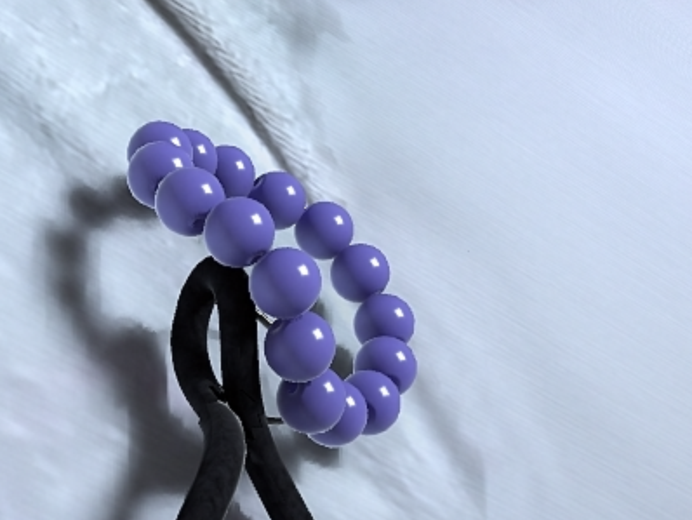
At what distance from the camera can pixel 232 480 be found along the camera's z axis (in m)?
0.174

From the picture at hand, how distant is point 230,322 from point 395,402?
0.034 meters

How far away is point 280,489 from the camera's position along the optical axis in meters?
0.195

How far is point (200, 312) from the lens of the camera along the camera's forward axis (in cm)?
20.4

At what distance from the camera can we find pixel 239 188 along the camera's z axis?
227mm

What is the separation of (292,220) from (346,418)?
4.0cm

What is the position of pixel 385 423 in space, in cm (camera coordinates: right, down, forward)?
(0.6, 2.5, 21.4)

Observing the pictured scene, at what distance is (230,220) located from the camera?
0.192m

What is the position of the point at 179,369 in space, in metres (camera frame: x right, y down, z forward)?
(-0.023, 0.015, 0.198)

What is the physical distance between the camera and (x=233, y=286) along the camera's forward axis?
0.640ft

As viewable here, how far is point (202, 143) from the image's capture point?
22.1cm

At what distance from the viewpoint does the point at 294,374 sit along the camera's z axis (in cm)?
19.3

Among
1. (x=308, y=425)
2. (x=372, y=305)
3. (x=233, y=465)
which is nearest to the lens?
(x=233, y=465)

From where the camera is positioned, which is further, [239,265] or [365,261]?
[365,261]

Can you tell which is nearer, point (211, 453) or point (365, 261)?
point (211, 453)
